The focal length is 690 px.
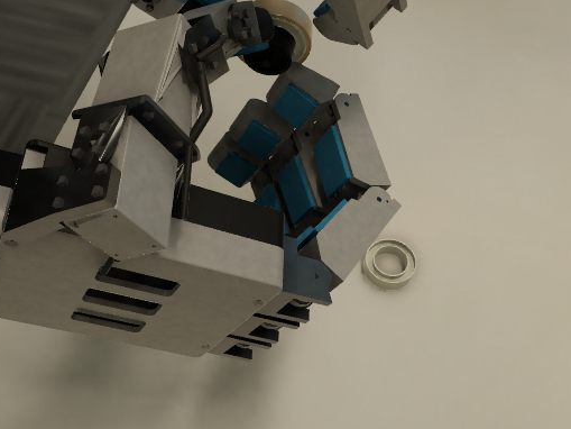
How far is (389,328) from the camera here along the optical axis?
1.691ft

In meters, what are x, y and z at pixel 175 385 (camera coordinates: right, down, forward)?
(-0.078, 0.121, 0.481)

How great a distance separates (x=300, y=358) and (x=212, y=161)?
0.17 metres

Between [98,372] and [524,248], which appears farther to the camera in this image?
[524,248]

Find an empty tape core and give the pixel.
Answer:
[373, 252]

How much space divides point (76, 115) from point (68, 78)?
4.855 feet

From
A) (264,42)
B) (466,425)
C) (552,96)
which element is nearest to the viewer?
(264,42)

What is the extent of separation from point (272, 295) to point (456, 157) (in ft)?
1.17

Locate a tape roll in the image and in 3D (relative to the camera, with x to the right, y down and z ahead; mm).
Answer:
(286,16), at (0, -96, 342)

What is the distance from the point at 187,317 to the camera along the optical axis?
1.041 ft

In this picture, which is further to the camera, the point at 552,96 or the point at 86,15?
the point at 86,15

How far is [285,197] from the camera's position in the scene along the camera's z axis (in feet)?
1.28

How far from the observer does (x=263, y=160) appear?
39.6 centimetres

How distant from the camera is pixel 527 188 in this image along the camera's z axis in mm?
594

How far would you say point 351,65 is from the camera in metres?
0.66

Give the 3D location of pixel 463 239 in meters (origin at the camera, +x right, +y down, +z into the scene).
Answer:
(0.142, 0.021, 0.562)

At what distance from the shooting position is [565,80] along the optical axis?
666mm

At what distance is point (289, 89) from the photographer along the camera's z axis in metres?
0.36

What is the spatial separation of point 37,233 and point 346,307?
320 mm
